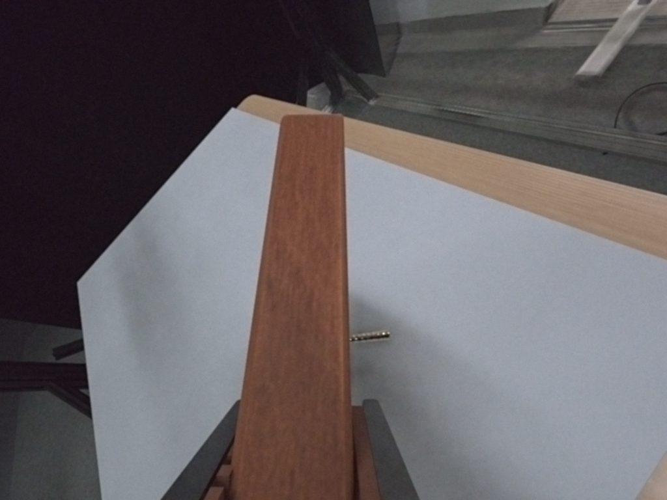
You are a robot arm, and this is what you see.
Operator: Say whether the point at (122, 262) is located less than 30cm from the camera that shot this.
Robot: nope
Operator: Say whether the point at (502, 167) is located less than 15cm from the camera that shot this.
Robot: nope
Operator: Say whether the point at (182, 357) is located less than 48cm from the camera that shot this.
Robot: yep
Operator: Say whether the point at (377, 17) is located less than 260cm from the camera that shot this.
Robot: yep
Operator: Say whether the point at (110, 183) is located less than 60cm from the camera that shot this.
Robot: nope
Operator: Say whether the point at (439, 335) is located less than 30cm from the camera that shot this.
Robot: yep
